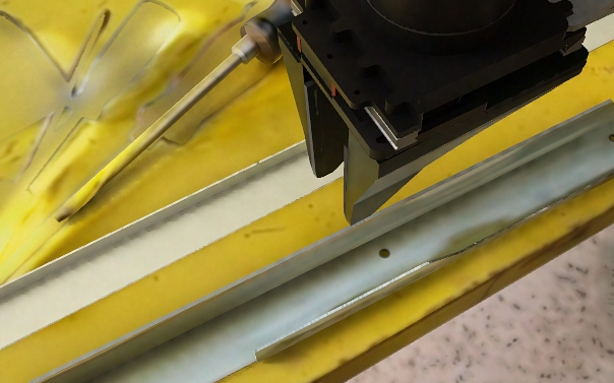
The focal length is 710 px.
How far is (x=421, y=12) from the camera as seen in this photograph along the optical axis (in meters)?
0.241

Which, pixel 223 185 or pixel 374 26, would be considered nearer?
pixel 374 26

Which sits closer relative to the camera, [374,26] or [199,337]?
[374,26]

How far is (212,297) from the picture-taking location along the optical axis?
352 millimetres

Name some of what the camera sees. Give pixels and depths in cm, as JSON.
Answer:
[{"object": "dark-handled screwdriver", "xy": [261, 47], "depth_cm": 45.2}, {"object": "grey metal rail", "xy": [236, 316], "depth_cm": 36.9}, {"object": "long pale metal strip", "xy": [189, 218], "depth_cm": 40.5}]

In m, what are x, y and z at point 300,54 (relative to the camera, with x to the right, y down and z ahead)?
(-0.003, -0.055, 0.290)

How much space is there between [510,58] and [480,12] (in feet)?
0.079

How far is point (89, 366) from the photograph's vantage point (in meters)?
0.344

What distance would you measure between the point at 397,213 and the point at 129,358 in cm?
15.9

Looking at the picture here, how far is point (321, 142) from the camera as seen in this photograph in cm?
33.1

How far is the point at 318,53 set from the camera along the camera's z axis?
0.267m

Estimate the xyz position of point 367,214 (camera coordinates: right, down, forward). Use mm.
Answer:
(29, 11, 335)

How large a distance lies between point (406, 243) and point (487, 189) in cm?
6.0

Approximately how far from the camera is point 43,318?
37.5 cm

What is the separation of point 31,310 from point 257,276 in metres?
0.125

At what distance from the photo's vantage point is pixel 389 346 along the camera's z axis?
375 millimetres

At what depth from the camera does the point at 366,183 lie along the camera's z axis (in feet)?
0.925

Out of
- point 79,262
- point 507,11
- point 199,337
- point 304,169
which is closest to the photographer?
point 507,11
